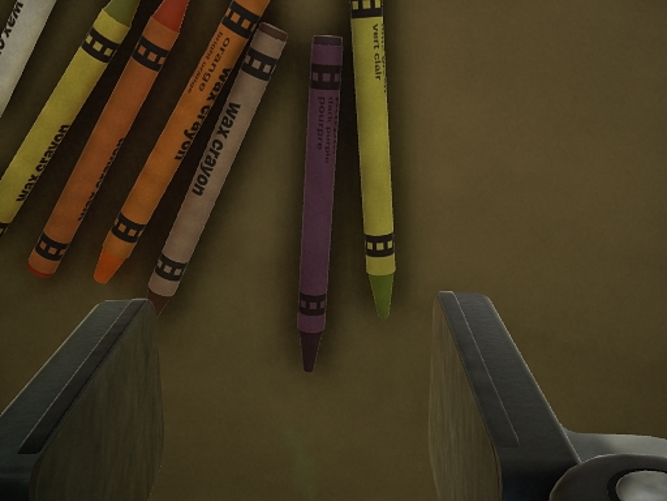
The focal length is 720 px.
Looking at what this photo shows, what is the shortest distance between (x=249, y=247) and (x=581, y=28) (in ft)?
0.340

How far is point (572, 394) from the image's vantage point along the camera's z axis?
21.0 cm

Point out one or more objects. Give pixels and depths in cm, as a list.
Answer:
- yellow green crayon (370, 103): 17.9 cm
- purple crayon (314, 278): 19.5 cm
- beige wrapped brown crayon (199, 195): 19.0 cm
- red orange crayon (138, 76): 18.1 cm

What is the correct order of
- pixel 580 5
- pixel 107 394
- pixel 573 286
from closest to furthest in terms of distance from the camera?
pixel 107 394 → pixel 580 5 → pixel 573 286

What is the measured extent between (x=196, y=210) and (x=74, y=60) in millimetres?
48

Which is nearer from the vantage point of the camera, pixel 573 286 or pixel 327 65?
pixel 327 65

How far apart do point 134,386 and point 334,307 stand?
0.133 metres

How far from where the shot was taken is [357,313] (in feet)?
0.677

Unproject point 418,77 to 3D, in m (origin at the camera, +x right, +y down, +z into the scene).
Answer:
(0.022, -0.044, 0.184)

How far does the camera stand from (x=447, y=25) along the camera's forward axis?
180mm

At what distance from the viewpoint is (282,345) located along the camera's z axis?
211 millimetres

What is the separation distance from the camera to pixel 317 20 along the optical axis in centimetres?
18.1

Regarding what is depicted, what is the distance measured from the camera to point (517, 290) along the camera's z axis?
20.1cm

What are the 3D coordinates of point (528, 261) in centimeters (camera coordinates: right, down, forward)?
(5.4, 0.3, 19.8)

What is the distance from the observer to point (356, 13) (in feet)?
0.567

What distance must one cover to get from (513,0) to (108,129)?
0.107m

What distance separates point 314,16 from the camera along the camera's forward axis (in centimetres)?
18.1

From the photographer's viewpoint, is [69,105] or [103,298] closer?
[69,105]
